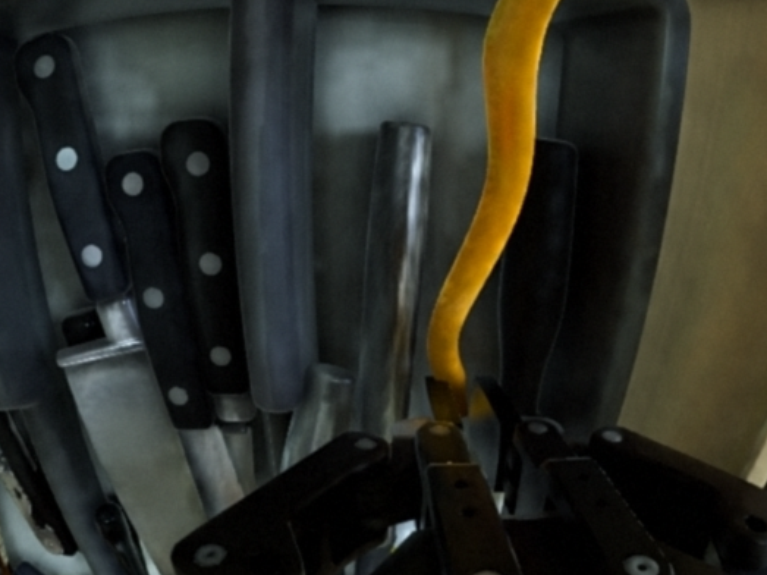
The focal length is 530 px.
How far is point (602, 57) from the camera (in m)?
0.14
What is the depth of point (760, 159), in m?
0.12
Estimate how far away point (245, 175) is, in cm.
13.2
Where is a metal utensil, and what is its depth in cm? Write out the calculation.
Position in the image: (393, 368)
Edge pixels: (363, 280), (422, 284)
Apparent span = √((422 − 363)² + (284 − 280)²) = 59 px
True span ≈ 1.9 cm
Distance = focal length × true span ÷ apparent span = 530 × 1.9 ÷ 59 = 17.1 cm
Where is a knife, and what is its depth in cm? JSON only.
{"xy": [134, 411], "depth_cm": 18.6}
